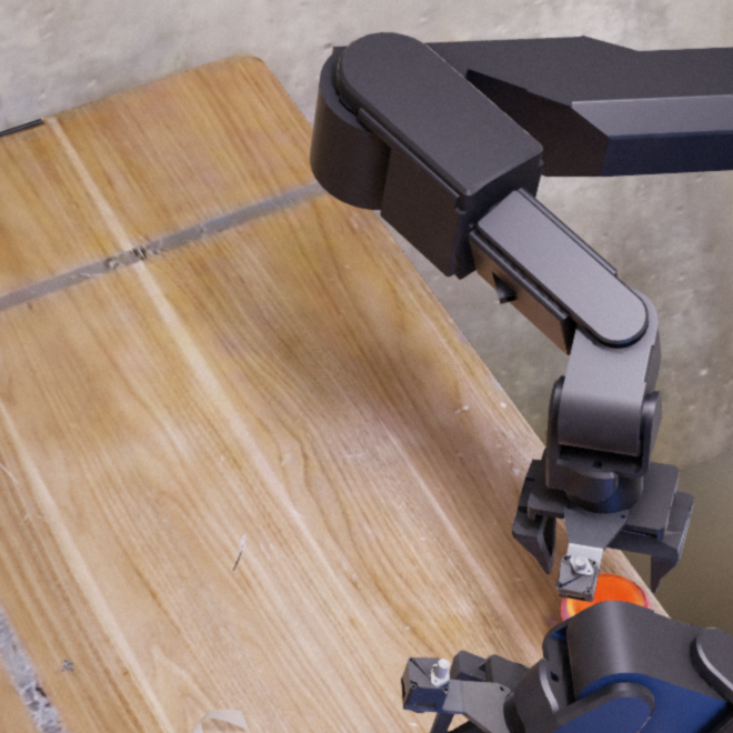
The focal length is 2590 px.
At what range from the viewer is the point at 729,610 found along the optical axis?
3.15m

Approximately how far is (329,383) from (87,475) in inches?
8.84

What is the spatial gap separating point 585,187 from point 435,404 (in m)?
0.76

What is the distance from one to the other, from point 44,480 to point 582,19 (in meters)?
0.89

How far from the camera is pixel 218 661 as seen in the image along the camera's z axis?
2033 millimetres

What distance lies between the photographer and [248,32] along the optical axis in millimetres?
2564

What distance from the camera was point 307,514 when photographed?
213.6cm

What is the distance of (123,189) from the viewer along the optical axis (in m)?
2.44

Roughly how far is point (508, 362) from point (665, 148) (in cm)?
107.7

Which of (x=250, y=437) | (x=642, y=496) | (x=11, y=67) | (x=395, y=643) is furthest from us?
(x=11, y=67)

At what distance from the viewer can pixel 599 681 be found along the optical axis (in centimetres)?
159.9

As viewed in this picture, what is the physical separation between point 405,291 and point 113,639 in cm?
45.2

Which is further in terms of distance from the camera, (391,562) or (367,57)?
(391,562)

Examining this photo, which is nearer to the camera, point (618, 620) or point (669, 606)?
point (618, 620)

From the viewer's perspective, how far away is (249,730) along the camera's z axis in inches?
78.12

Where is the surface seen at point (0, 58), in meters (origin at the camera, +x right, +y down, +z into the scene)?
(-0.345, -0.291, 2.452)

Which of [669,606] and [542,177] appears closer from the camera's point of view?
[542,177]

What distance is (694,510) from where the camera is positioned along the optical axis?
3.27 metres

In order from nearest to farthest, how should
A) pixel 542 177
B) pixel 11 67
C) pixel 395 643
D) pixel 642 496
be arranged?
pixel 642 496
pixel 395 643
pixel 11 67
pixel 542 177

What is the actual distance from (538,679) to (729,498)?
5.522 ft

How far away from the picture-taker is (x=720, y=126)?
1.98 metres

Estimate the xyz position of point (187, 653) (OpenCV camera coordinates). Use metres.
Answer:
(-0.141, 0.225, 2.040)

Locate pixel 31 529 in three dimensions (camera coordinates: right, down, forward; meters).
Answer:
(-0.275, 0.134, 2.141)
